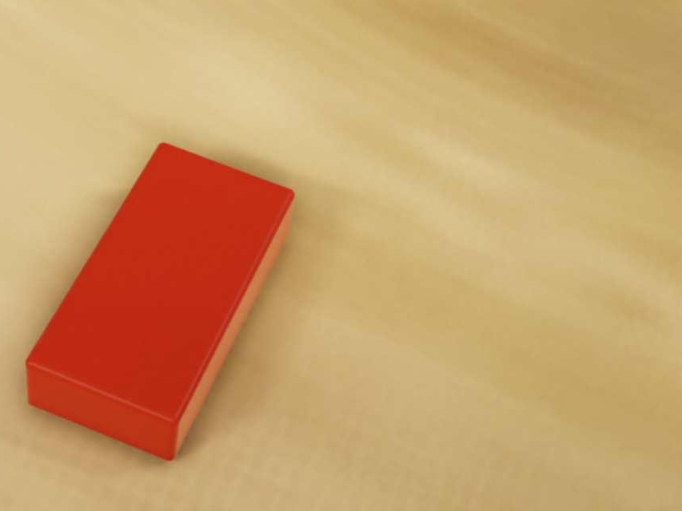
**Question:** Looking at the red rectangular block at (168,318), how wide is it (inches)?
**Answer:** 1.2 inches

